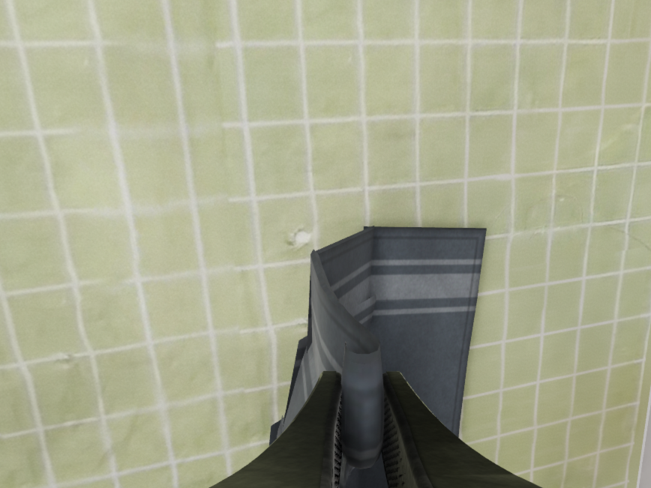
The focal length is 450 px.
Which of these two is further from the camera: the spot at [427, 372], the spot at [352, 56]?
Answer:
the spot at [427, 372]
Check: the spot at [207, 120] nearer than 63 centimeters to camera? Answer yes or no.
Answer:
yes
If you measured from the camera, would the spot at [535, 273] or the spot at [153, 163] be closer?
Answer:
the spot at [153, 163]
